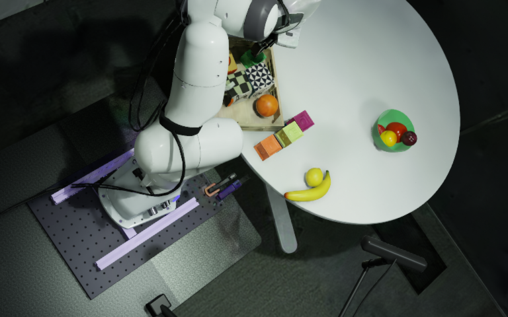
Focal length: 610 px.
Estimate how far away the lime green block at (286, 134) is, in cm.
188.1
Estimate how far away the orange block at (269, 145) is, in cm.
202.4
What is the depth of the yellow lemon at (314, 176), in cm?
192.6
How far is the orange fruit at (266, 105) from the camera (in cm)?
191.3
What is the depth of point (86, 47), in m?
2.57
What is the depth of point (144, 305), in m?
1.60
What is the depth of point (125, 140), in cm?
171.6
